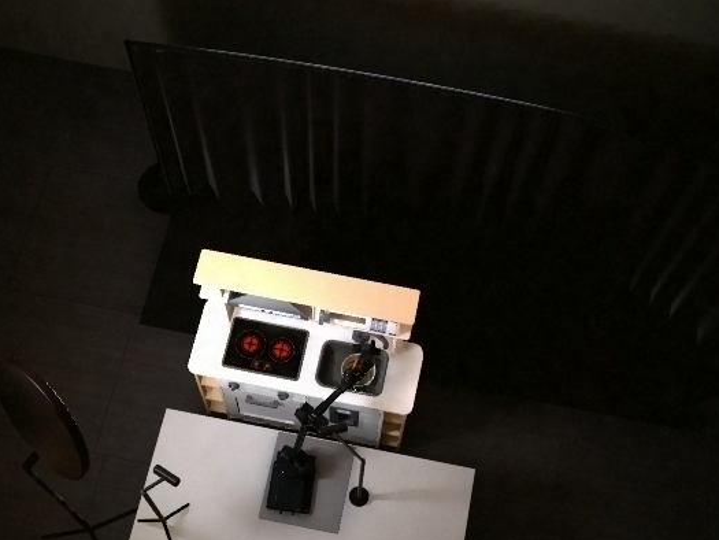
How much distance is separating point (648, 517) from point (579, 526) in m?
0.276

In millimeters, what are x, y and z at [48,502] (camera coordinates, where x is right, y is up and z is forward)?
(-1187, -887, 4095)

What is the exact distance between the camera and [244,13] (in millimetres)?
4358

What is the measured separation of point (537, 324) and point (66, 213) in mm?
2062

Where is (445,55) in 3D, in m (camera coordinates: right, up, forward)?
(0.351, 0.871, 4.342)

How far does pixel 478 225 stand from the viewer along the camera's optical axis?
14.760 feet

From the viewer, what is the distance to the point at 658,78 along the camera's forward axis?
420.0cm

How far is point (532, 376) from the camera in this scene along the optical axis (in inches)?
171.26

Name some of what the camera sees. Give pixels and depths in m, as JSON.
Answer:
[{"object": "microwave door", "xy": [341, 317], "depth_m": 3.508}]

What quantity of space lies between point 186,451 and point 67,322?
0.974 m

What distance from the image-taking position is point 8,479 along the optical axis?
13.546 feet

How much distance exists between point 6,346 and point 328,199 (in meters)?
1.457

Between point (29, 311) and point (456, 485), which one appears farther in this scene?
point (29, 311)

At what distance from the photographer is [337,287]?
3456 millimetres

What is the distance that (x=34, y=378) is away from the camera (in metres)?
2.590

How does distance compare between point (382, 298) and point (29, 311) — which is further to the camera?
point (29, 311)

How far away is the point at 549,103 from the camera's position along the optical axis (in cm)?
449.3
